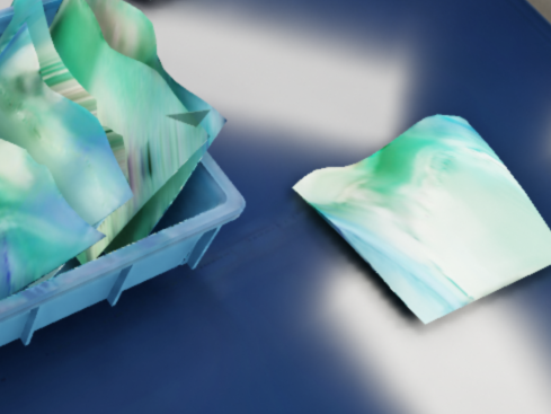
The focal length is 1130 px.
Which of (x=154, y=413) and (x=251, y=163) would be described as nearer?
(x=154, y=413)

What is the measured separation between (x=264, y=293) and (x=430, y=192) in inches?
2.61

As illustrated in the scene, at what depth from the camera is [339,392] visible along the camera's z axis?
0.327m

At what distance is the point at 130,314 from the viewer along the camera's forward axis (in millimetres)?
329

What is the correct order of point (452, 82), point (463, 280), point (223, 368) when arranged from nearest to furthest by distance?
1. point (223, 368)
2. point (463, 280)
3. point (452, 82)

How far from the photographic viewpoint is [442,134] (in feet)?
1.279

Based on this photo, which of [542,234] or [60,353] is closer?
[60,353]

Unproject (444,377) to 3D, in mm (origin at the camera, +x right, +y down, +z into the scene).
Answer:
(50, 50, 337)

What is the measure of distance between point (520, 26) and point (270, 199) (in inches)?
5.61

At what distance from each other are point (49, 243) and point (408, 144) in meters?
0.140

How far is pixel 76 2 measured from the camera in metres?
0.320

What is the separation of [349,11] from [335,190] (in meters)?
0.096

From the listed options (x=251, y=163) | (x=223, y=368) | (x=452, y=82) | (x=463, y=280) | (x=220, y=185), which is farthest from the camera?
(x=452, y=82)

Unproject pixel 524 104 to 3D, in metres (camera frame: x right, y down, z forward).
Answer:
(0.091, -0.038, 0.417)

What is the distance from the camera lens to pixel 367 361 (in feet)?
1.099

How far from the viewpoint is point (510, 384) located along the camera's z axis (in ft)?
1.116

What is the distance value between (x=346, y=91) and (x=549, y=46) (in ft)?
0.299

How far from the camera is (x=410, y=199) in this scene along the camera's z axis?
362mm

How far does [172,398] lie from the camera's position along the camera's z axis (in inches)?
12.39

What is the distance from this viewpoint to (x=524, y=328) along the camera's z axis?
354 mm

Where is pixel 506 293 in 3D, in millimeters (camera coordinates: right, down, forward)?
(73, 27, 361)

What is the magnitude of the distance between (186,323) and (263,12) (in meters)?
0.142

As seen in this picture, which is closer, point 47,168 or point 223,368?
point 47,168
